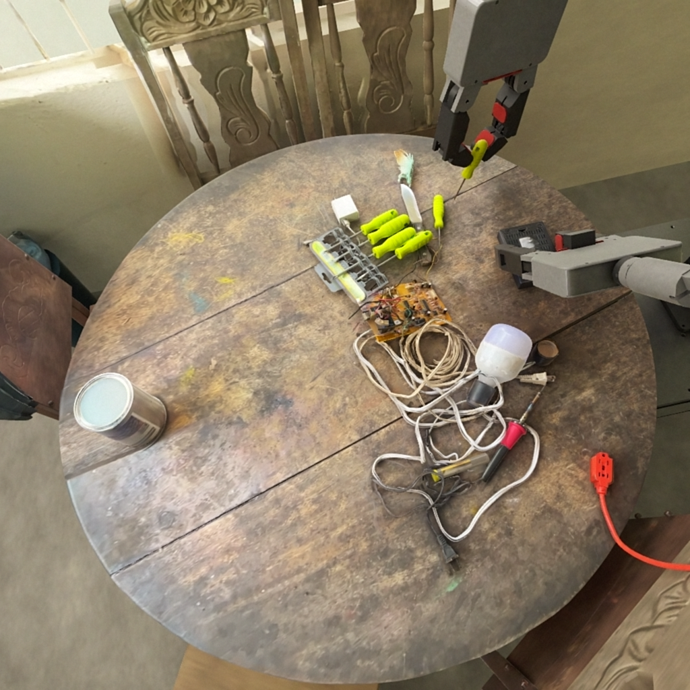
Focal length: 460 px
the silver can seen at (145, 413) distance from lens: 32.0 in
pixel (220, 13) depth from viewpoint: 41.9 in
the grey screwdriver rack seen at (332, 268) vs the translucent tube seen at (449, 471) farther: the grey screwdriver rack
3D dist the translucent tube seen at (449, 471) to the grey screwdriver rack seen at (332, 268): 18.4 in
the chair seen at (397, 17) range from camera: 46.5 in
